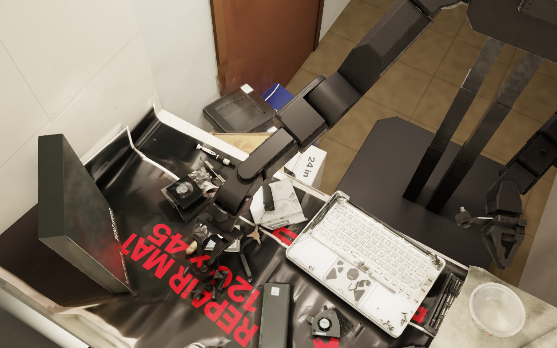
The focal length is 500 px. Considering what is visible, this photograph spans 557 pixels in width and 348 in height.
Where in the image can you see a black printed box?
(86,243)

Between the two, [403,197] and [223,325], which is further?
[403,197]

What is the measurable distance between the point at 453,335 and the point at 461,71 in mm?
1746

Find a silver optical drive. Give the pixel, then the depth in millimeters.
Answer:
(294, 211), 1272 millimeters

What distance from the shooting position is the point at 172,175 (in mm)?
1322

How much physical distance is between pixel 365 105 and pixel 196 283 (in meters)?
1.483

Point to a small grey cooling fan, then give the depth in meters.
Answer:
(323, 326), 1.129 meters

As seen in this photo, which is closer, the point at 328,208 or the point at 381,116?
the point at 328,208

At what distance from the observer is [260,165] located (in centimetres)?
110.0

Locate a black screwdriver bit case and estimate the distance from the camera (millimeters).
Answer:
[441,299], 1170 millimeters

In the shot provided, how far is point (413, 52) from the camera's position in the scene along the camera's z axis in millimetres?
2576

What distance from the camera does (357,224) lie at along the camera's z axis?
1.256 m

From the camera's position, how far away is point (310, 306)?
1.158 m

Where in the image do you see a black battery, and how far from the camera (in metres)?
(272, 304), 1.141 metres

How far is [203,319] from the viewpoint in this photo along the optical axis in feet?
3.735

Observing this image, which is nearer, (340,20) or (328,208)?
(328,208)

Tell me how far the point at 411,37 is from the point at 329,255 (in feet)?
1.761

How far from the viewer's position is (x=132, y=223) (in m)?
1.251

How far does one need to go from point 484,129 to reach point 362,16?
4.924ft

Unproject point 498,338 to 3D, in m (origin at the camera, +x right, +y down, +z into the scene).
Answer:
(0.500, 0.373, 1.127)

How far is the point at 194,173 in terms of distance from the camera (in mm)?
1282

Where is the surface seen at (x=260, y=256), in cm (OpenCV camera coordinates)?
(-4.4, 20.3, 121.8)
